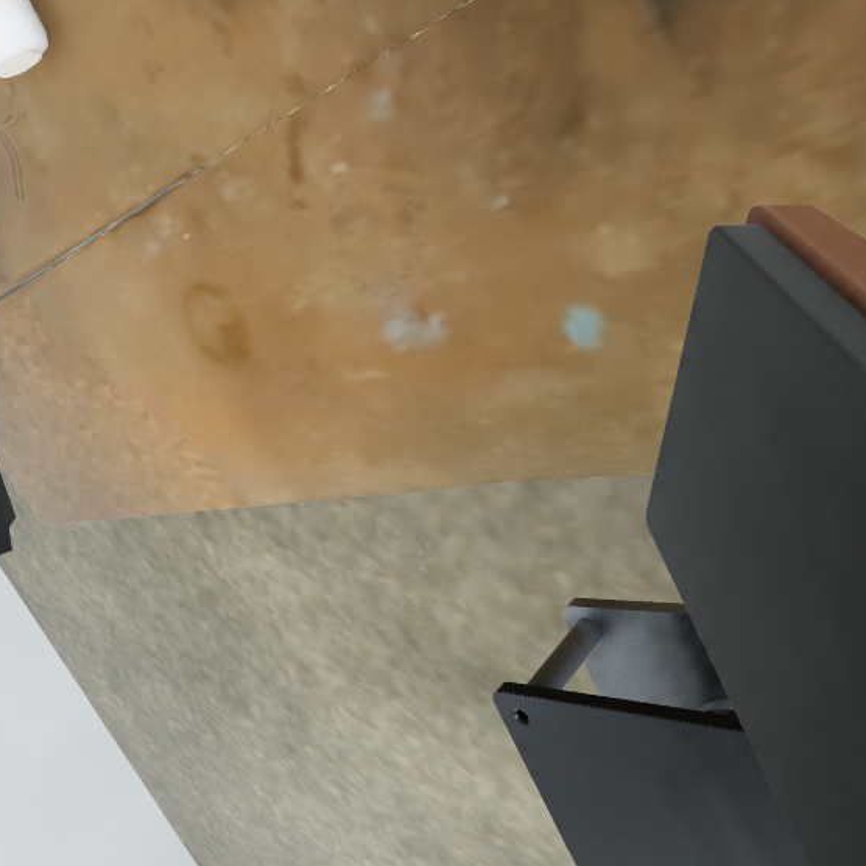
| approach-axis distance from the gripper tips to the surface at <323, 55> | 0.26 meters. |
